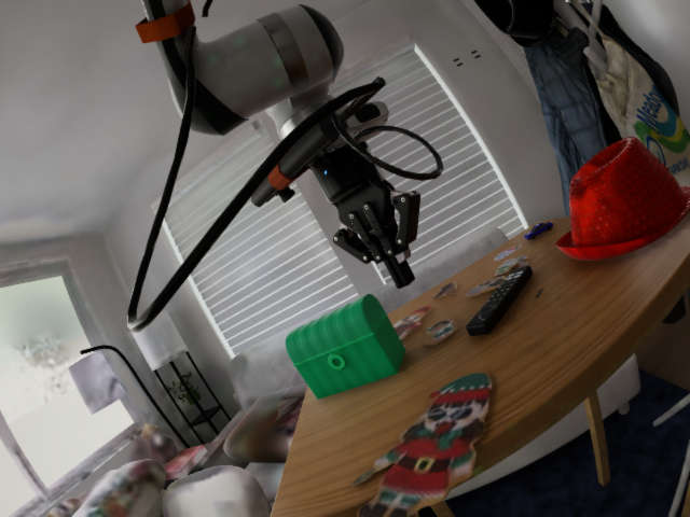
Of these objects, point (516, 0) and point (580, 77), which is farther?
point (580, 77)

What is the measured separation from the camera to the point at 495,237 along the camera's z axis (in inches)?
54.44

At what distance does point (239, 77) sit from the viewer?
0.821 feet

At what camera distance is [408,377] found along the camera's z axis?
347 mm

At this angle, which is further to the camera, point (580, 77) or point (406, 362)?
point (580, 77)

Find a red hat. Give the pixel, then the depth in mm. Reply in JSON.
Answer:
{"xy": [603, 192], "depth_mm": 283}

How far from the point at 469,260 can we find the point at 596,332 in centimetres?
123.1

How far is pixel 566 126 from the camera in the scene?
0.556m

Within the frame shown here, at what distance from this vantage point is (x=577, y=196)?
1.074ft

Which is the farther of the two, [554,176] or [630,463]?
[554,176]

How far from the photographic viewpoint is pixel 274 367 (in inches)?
61.09

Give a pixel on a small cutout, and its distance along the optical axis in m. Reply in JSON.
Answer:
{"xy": [447, 326], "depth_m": 0.417}

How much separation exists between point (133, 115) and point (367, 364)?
168.7cm

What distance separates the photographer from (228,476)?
83.3 cm

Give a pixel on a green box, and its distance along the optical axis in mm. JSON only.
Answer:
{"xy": [322, 351], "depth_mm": 396}

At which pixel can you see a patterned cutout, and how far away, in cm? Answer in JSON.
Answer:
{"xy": [423, 477], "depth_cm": 17.7}

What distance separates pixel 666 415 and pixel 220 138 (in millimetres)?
2505

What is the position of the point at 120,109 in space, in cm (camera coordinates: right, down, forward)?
(-110.1, -73.1, 118.9)

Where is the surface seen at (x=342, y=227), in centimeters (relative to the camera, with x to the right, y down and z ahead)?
(-0.3, -3.9, 40.7)

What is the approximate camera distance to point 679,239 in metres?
0.207

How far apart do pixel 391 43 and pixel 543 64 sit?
1.318 m
